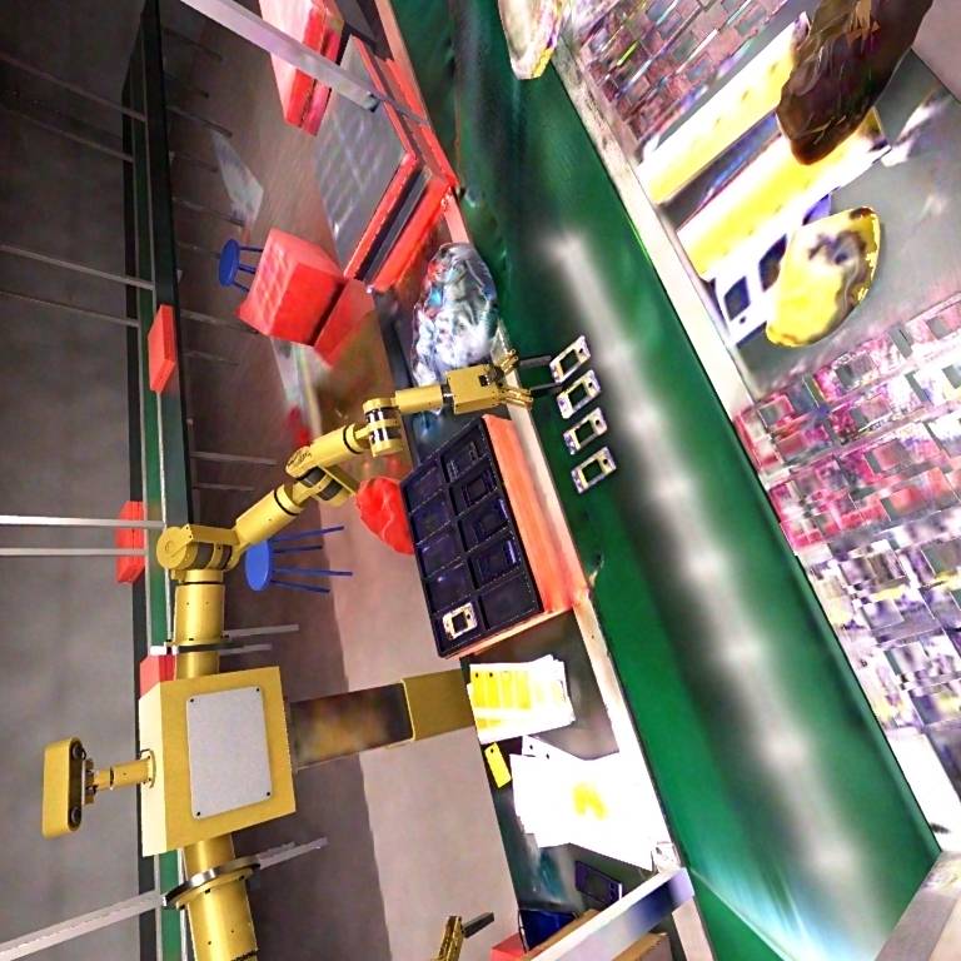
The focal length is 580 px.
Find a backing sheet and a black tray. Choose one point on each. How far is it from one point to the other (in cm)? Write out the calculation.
Backing sheet: pixel (538, 677), depth ≈ 121.0 cm
Black tray: pixel (443, 531), depth ≈ 134.7 cm
Offset across the image ≈ 35.9 cm
Depth offset = 134.7 - 121.0 = 13.7 cm
Total distance = sqrt(offset across the image^2 + depth offset^2) = sqrt(35.9^2 + 13.7^2) = 38.4 cm
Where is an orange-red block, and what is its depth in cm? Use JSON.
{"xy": [531, 512], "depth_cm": 122.6}
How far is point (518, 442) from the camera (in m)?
1.318
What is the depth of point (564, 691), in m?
1.156
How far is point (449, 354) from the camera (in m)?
1.436
